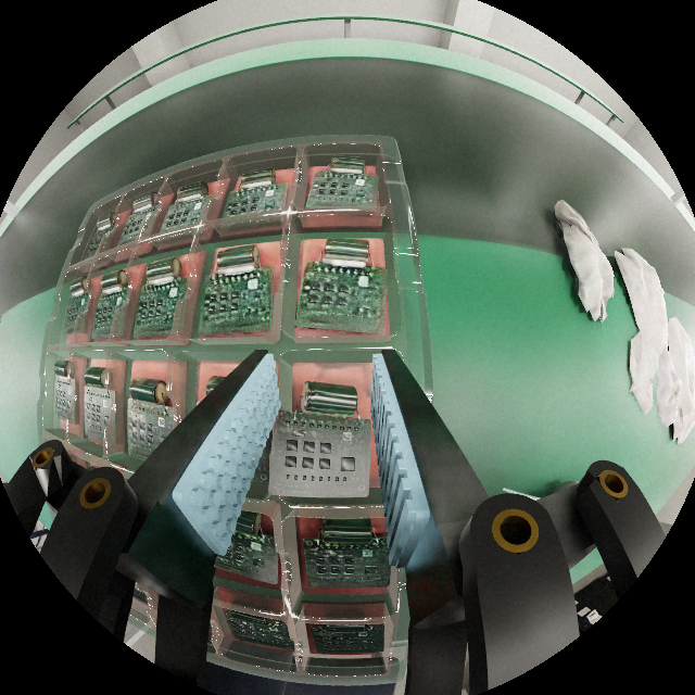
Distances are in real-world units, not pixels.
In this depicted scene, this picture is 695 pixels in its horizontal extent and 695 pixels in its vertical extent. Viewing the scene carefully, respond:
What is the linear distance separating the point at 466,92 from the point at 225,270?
50.6cm

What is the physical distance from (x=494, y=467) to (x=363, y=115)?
37.3 centimetres

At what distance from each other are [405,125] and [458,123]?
0.282 feet

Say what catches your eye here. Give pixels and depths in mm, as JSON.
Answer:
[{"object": "crumpled white wipe", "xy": [588, 258], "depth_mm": 144}]

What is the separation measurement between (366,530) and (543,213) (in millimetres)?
316

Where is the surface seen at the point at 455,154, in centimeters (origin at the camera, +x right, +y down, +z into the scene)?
(11.5, -20.5, 20.0)

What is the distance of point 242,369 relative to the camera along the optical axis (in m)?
0.069

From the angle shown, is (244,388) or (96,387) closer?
(244,388)

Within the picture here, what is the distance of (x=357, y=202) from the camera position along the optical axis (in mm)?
167

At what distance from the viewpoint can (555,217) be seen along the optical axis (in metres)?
0.172

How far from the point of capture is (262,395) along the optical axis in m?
0.071

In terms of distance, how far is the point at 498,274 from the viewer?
0.166m

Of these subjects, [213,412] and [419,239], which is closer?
[213,412]

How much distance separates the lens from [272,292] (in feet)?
0.494

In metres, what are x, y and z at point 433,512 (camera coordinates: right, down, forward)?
(0.012, 0.022, 0.028)

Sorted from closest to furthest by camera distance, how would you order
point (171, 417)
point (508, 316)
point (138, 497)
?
1. point (138, 497)
2. point (171, 417)
3. point (508, 316)

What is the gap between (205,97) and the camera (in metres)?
0.260

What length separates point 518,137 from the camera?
222 millimetres
